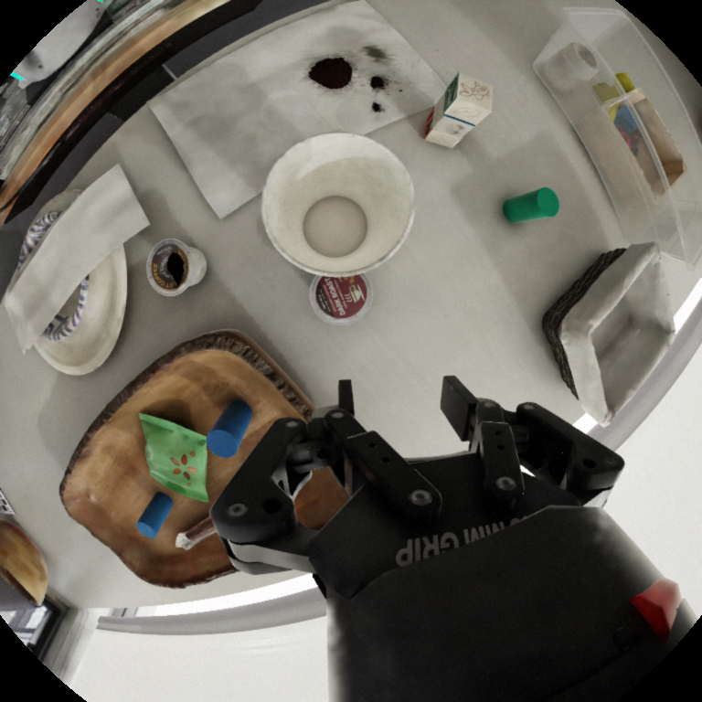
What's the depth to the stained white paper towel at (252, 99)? ~0.218 meters
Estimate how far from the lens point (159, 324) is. ~0.275 meters
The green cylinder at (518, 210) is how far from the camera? ~0.242 meters
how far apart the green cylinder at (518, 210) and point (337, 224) ~0.177 meters
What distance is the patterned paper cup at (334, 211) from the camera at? ~0.254 meters
